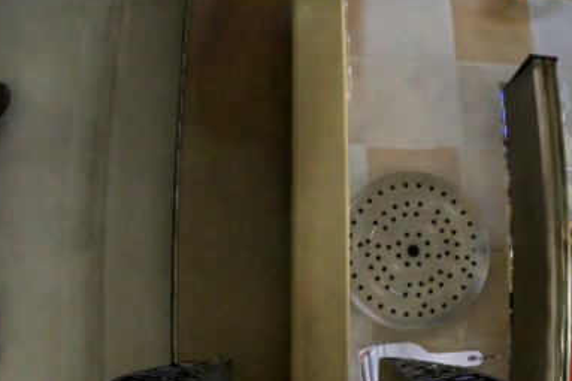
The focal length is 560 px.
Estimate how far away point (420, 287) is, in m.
0.798
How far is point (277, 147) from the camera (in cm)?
22.7
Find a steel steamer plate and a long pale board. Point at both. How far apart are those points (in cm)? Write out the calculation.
Steel steamer plate: pixel (396, 257), depth: about 79.9 cm
Long pale board: pixel (327, 81), depth: about 16.2 cm
Gap across the image: about 13.8 cm
Depth gap = 79.9 - 16.2 = 63.7 cm
Straight-line distance = sqrt(gap across the image^2 + depth gap^2) = sqrt(13.8^2 + 63.7^2) = 65.2 cm
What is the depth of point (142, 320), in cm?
25.0
